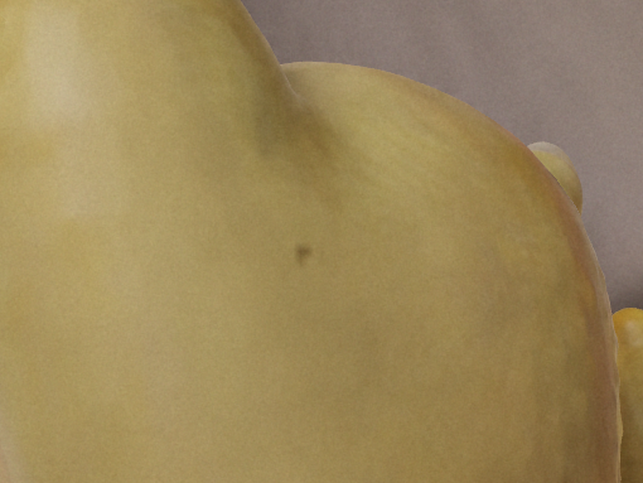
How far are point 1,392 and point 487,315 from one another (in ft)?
0.142

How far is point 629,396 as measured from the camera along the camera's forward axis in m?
0.180

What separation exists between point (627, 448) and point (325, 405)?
0.115m

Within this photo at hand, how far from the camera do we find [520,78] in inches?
8.49

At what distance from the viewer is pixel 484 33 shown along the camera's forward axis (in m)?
0.217

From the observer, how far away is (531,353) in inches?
3.53

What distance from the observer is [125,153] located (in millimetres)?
77

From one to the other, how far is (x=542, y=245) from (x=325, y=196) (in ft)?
0.078

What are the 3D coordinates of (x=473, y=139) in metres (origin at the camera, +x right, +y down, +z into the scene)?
(0.015, -0.010, 0.100)

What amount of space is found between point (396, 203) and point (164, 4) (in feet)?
0.086

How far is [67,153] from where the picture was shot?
0.077m

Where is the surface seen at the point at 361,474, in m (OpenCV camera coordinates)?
(0.003, 0.019, 0.079)

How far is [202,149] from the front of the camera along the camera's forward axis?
7.9cm

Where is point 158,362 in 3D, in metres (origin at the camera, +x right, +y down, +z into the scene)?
(-0.013, 0.009, 0.076)

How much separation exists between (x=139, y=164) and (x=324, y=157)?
1.8cm

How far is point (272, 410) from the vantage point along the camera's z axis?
78 mm

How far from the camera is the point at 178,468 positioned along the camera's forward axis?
0.252 feet
